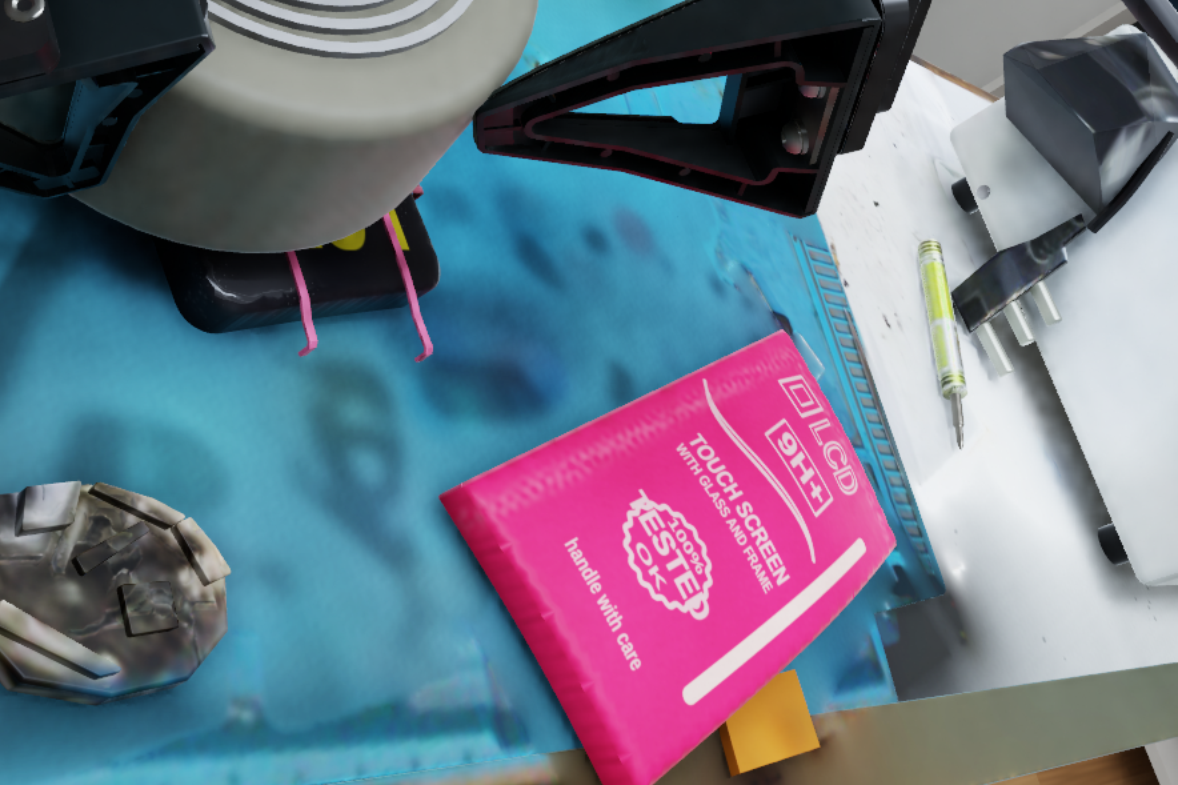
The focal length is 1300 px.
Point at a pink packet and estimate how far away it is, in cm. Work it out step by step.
Location: (693, 572)
Endpoints: (611, 411), (766, 683)
Apparent size = √((766 − 611)² + (683 − 411)²) = 313 px
Real size ≈ 8.4 cm
Depth = focal length × real size / apparent size = 1300 × 8.4 / 313 = 34.9 cm
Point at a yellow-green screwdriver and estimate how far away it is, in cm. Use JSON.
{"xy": [956, 388], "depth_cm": 54.0}
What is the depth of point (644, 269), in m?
0.43
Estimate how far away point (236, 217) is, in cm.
27.0
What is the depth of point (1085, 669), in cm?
52.2
